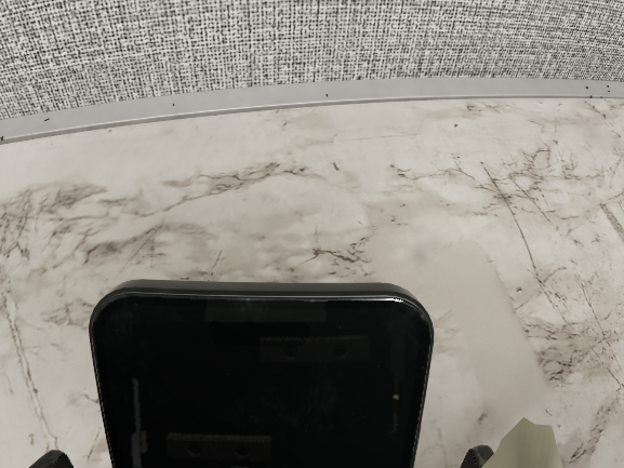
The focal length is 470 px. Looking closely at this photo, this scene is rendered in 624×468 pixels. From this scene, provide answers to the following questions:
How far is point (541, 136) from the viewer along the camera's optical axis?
0.363m

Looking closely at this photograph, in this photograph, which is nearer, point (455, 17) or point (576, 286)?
point (576, 286)

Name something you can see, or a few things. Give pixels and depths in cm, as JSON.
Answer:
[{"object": "black phone", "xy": [279, 449], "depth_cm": 9.5}]

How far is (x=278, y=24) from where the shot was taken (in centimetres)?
35.0

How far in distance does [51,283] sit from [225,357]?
22.5cm

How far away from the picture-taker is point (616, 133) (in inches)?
14.88

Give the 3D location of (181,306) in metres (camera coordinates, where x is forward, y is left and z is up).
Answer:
(0.087, 0.025, -0.014)

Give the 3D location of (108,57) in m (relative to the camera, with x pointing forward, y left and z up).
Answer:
(0.341, 0.167, 0.144)

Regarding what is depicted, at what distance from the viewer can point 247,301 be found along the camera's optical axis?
0.087 metres

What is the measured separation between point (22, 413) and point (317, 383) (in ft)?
0.712

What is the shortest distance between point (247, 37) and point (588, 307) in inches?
12.91

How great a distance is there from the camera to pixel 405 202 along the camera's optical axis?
0.314m

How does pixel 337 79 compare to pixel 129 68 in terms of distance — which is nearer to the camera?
pixel 129 68

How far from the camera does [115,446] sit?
3.67 inches

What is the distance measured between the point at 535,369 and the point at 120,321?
0.818ft

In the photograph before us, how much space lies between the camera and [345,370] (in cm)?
9.2

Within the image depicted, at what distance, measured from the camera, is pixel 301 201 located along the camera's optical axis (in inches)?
12.16

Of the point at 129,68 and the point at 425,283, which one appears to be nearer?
the point at 425,283
